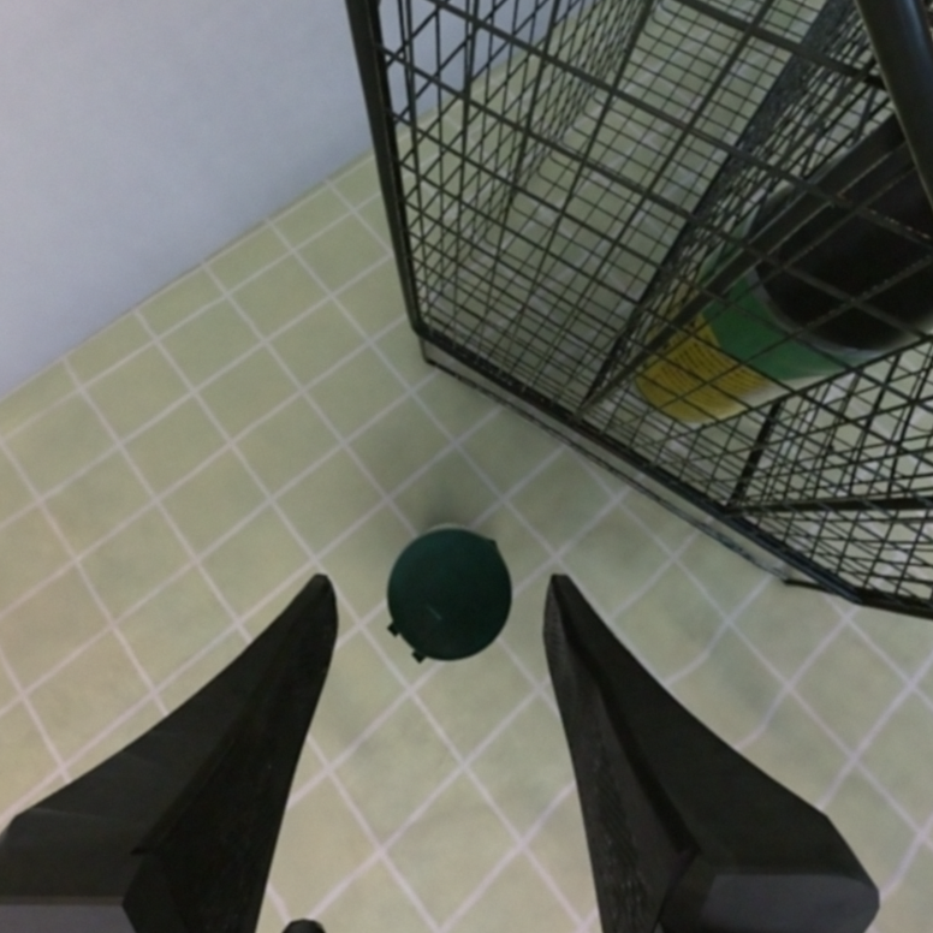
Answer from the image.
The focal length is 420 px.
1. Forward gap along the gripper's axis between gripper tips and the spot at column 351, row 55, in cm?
18.5
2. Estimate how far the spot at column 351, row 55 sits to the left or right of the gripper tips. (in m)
0.052 left
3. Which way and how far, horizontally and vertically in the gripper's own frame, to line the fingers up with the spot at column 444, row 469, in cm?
0.2 left and 1.4 down
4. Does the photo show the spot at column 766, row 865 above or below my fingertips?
below
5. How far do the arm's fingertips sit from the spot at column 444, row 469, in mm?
108
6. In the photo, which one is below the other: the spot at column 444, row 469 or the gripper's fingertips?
the gripper's fingertips
